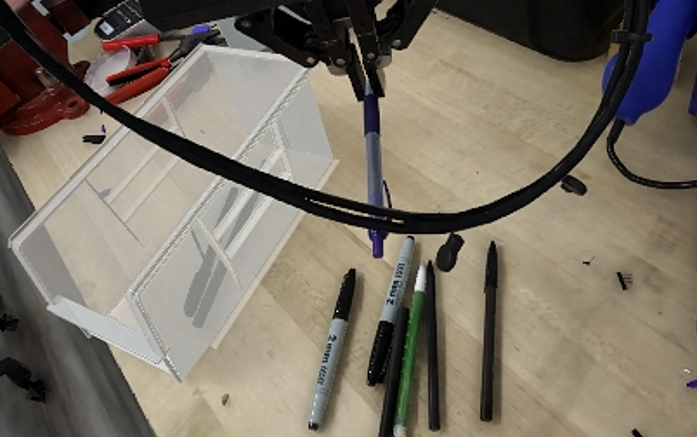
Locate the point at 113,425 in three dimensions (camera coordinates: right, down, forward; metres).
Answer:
(-0.605, 0.532, 1.558)

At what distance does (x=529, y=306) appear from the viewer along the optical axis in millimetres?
458

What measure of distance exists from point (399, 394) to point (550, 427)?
0.341 ft

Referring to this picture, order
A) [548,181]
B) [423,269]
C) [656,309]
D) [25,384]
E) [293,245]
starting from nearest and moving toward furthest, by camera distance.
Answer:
[548,181] → [656,309] → [423,269] → [293,245] → [25,384]

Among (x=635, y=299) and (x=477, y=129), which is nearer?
(x=635, y=299)

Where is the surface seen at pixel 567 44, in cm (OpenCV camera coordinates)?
(22.8, -18.1, 59.6)

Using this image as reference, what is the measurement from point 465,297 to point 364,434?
131mm

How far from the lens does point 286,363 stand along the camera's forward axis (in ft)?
1.57

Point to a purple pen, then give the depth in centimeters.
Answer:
[373, 167], 37.0 centimeters

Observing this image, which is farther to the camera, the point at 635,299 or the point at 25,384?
the point at 25,384

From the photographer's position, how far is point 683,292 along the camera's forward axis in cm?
43.5

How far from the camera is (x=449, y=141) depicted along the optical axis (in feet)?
1.93

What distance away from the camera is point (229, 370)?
0.49 metres

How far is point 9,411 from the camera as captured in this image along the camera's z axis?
1665 millimetres

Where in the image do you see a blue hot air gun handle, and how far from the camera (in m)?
(668,44), 0.470 m

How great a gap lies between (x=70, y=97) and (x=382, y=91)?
1.863 ft

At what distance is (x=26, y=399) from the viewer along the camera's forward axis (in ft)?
5.50

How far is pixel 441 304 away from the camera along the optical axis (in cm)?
47.8

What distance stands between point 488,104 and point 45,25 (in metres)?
0.57
